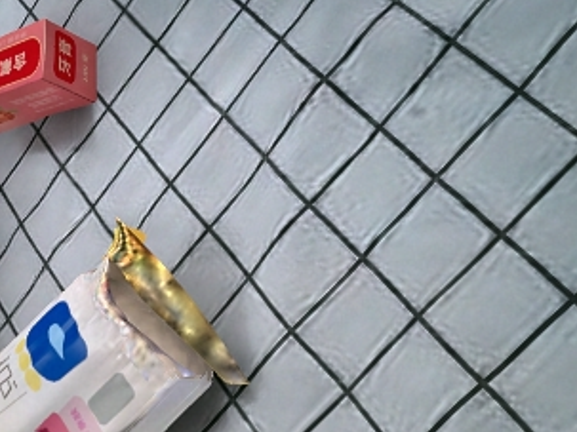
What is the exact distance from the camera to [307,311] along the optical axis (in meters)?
0.38

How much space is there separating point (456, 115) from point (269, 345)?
0.439 feet

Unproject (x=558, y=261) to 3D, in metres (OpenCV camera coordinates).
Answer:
(0.105, 0.018, 0.329)

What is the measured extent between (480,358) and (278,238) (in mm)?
110

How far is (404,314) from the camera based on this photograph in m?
0.35

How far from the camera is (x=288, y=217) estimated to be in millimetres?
389

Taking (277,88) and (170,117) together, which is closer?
(277,88)

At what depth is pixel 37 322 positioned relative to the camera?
0.40 meters

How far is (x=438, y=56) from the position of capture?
37.1 cm

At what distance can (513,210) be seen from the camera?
0.34 m

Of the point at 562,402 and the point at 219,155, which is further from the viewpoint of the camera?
the point at 219,155

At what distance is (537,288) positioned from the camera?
1.084 feet

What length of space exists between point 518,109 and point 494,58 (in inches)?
1.03

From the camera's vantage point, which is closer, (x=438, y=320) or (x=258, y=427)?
(x=438, y=320)

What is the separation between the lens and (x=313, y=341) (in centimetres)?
37.2

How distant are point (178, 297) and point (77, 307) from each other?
51 millimetres

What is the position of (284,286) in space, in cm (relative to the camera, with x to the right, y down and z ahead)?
(-0.2, 3.4, 38.4)
